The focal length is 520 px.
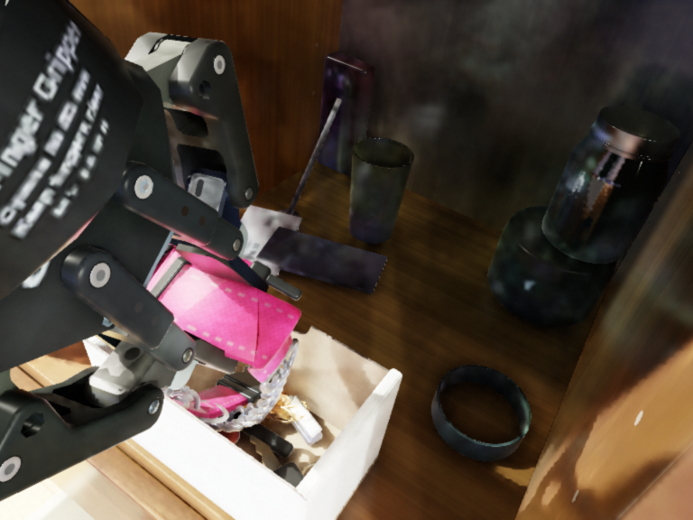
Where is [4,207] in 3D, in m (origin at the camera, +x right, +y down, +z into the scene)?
(-0.054, -0.008, 0.085)

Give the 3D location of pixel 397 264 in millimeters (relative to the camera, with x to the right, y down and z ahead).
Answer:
(47, 5, 474)

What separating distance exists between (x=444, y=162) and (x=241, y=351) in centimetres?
38.0

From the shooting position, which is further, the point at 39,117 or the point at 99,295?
the point at 99,295

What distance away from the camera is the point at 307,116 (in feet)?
1.786

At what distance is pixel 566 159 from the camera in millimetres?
459

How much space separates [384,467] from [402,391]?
0.195 feet

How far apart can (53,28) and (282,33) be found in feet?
1.329

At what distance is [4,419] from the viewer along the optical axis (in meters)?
0.121

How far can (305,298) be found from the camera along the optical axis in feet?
1.409

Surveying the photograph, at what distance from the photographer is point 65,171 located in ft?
0.292

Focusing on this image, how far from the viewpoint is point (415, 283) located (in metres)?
0.457

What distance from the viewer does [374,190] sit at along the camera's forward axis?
45.0cm

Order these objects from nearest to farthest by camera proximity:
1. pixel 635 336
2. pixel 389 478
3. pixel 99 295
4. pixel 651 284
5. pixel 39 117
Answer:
pixel 39 117 → pixel 99 295 → pixel 635 336 → pixel 651 284 → pixel 389 478

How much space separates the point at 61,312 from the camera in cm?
13.0

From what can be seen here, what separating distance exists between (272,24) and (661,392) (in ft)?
1.344

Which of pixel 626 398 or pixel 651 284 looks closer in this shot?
pixel 626 398
